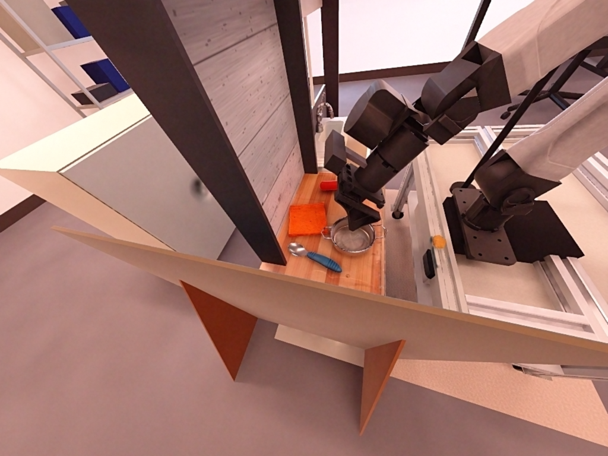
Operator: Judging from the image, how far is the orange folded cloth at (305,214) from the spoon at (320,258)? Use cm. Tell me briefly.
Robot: Roughly 14.0 centimeters.
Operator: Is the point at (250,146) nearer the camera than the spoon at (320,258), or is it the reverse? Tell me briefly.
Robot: The point at (250,146) is in front.
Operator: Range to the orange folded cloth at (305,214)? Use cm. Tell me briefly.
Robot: About 47.1 centimeters from the camera.
